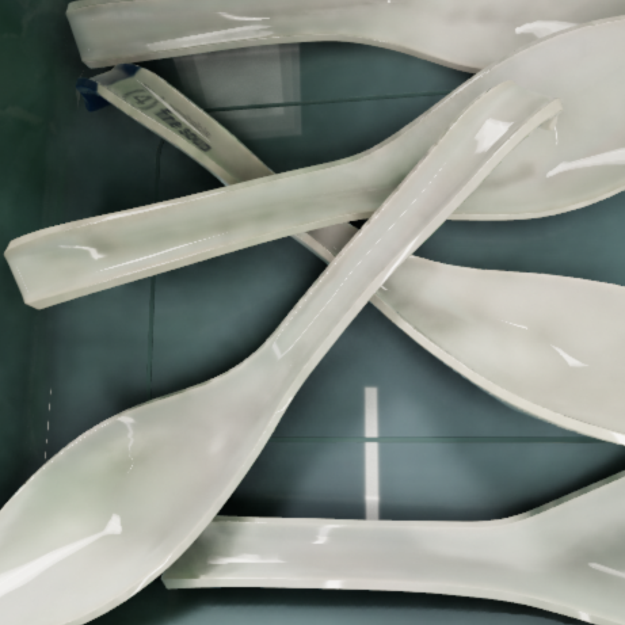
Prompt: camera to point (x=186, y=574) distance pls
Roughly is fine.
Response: 3 inches.

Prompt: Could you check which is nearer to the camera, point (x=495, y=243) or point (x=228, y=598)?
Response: The closer one is point (x=228, y=598).

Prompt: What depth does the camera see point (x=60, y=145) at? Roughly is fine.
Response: Point (x=60, y=145) sits about 4 inches away.

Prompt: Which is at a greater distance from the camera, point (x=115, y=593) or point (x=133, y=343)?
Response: Probably point (x=133, y=343).

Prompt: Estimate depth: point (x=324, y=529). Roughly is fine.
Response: Maybe 3 inches.

